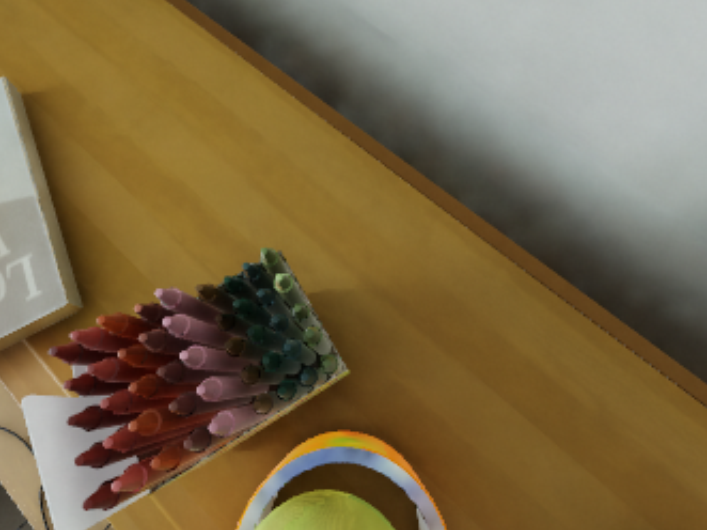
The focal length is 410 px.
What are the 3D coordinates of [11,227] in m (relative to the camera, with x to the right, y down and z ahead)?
(-0.205, -0.026, 0.242)

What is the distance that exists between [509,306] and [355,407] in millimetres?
108

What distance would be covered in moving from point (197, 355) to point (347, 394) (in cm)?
12.8

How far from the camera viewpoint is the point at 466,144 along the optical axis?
0.36 meters

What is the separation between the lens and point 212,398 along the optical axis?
0.13m

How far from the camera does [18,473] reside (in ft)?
2.02

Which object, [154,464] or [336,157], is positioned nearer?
[154,464]

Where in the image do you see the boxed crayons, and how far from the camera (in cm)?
(315, 340), 14.5 cm

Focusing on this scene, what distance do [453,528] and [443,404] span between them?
58 mm

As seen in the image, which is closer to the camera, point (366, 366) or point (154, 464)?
point (154, 464)

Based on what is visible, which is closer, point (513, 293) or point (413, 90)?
point (513, 293)

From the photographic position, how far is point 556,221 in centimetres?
36.6

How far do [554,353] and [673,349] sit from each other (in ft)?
0.80

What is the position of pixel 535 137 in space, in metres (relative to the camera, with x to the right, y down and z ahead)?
(0.139, -0.100, 0.304)

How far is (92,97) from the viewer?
289 mm

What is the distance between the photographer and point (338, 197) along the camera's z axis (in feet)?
0.88

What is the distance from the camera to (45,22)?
1.006 feet

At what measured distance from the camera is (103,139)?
280 millimetres
